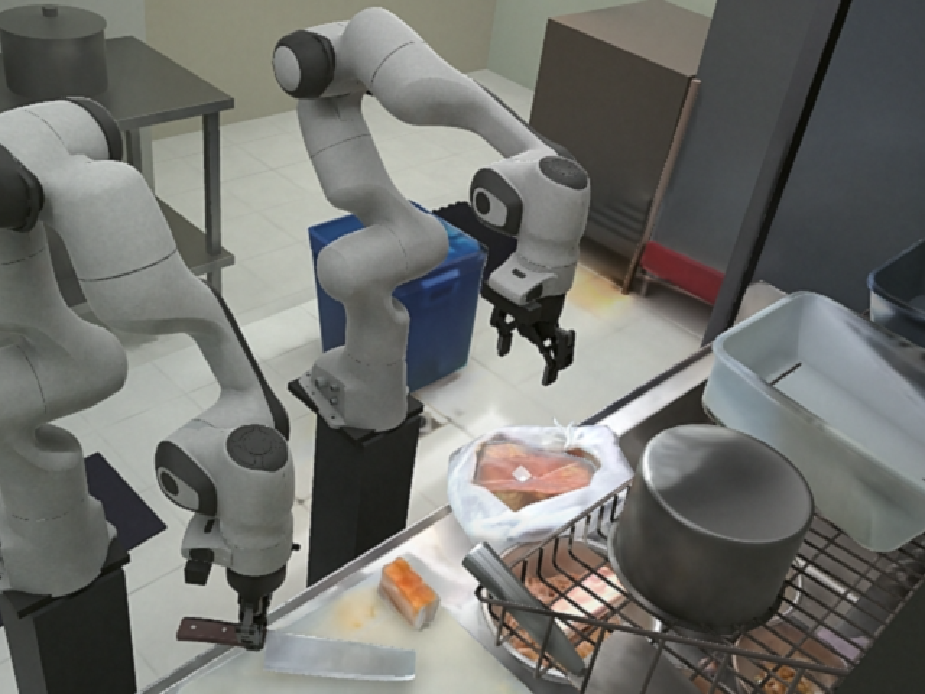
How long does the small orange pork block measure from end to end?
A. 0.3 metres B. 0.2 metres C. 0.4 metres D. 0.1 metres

D. 0.1 metres

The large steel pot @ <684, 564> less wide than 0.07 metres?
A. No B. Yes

A. No

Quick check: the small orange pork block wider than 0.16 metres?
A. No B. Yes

A. No

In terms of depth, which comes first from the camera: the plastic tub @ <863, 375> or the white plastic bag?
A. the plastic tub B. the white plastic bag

A. the plastic tub

